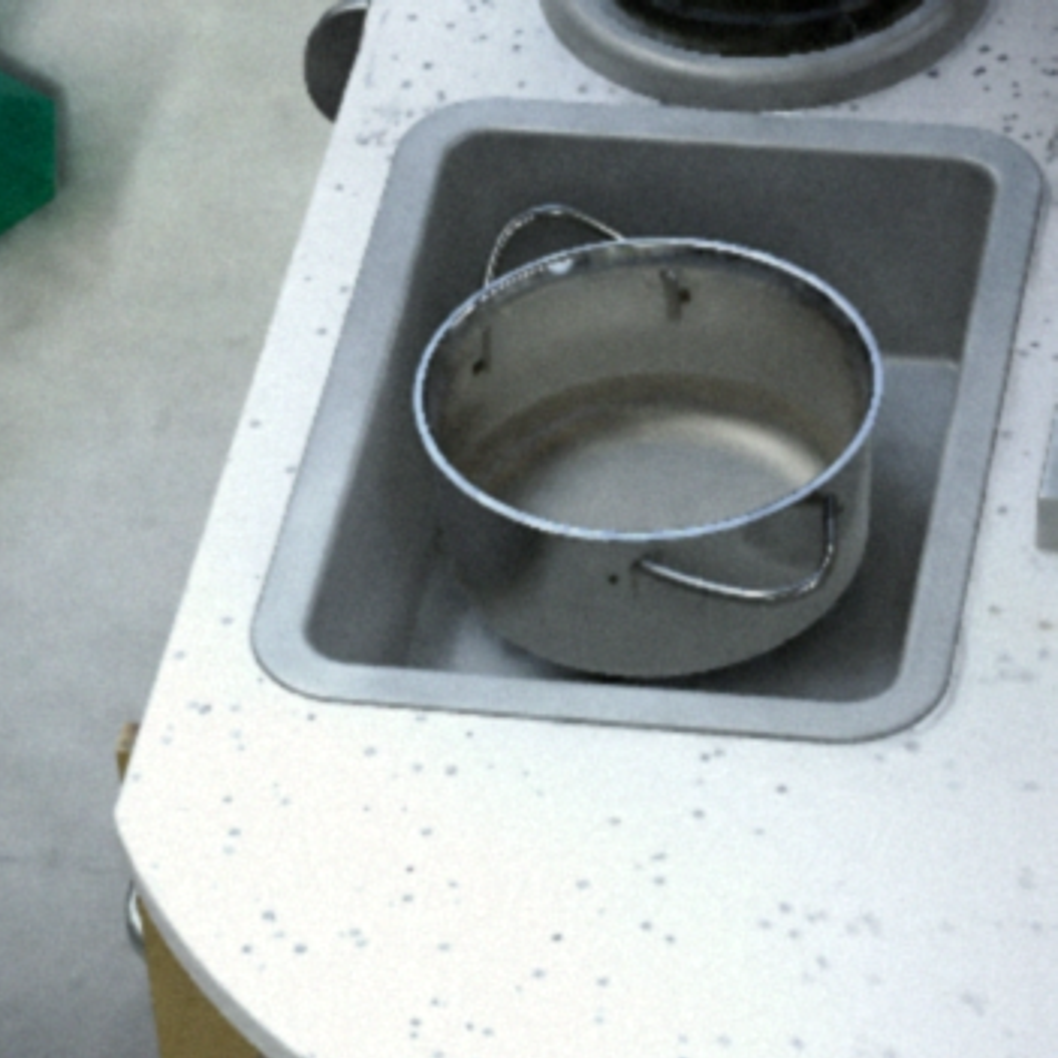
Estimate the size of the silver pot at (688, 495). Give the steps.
True size ≈ 12.8 cm
Opposite edges: (412, 400), (867, 505)
Size in the image = √((867 - 412)² + (505 - 400)²) = 467 px
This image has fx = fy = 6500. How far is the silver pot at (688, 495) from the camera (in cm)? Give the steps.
Distance from the camera = focal length × true size / size in the image = 6500 × 12.8 / 467 = 178.2 cm
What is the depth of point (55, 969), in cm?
244.1
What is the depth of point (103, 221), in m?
2.768
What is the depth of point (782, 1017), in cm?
160.7
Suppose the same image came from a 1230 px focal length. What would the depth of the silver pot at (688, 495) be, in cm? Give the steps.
Distance from the camera = focal length × true size / size in the image = 1230 × 12.8 / 467 = 33.7 cm
